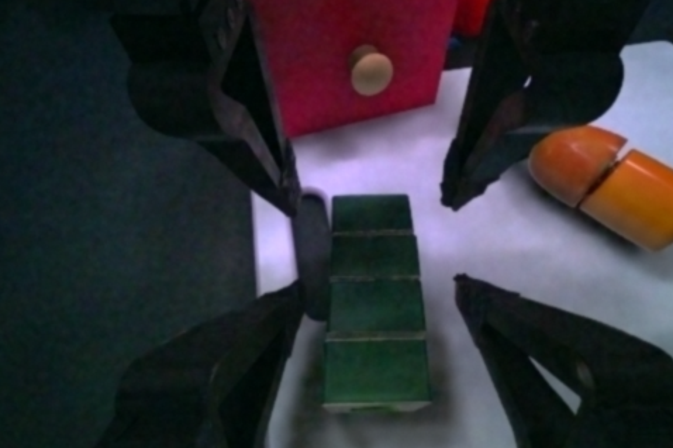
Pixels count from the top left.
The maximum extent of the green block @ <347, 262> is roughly 0.036 m.
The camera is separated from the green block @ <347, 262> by 0.141 m.
